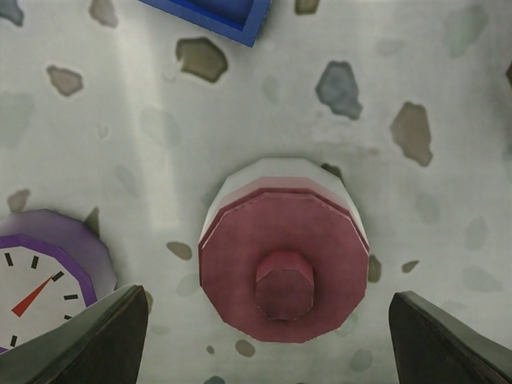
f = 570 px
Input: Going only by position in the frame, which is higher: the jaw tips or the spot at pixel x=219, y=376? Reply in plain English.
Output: The jaw tips are higher in the frame.
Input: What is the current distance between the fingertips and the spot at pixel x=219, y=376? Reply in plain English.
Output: The gap is 8.5 cm.
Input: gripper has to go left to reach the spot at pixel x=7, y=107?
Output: yes
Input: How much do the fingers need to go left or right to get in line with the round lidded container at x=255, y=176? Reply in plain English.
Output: Roughly 0.5 cm to the left.
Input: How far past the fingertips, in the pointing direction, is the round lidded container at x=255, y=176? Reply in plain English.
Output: Roughly 3.5 cm ahead of the tips.
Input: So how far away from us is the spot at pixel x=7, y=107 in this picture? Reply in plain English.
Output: Roughly 17.8 cm.
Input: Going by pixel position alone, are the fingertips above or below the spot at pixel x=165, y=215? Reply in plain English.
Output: The fingertips appear below the spot at pixel x=165, y=215 in the photo.
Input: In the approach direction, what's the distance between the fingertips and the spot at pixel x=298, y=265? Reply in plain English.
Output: 0.7 cm along the approach axis.
